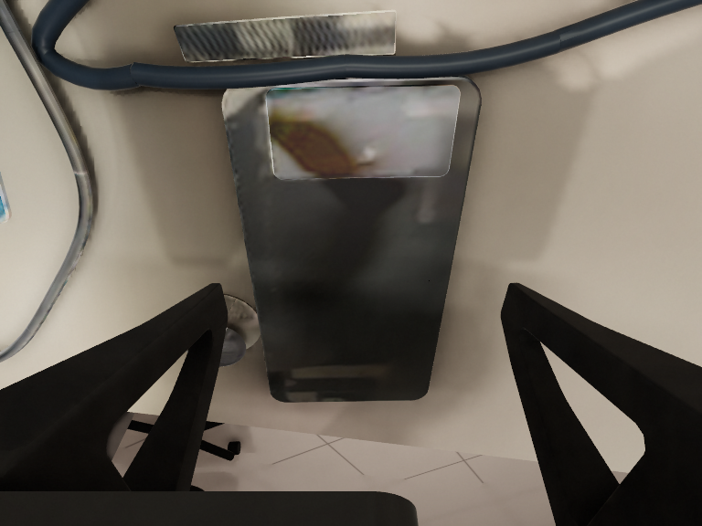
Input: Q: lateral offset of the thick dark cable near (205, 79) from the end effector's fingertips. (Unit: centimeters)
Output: left by 4.3 cm
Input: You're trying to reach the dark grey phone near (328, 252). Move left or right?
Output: left
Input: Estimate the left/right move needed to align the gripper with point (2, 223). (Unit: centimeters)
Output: left by 12.7 cm
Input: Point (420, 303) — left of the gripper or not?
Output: no
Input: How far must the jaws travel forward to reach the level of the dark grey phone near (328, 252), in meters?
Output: approximately 0.021 m
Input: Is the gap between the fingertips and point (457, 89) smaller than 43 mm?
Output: no
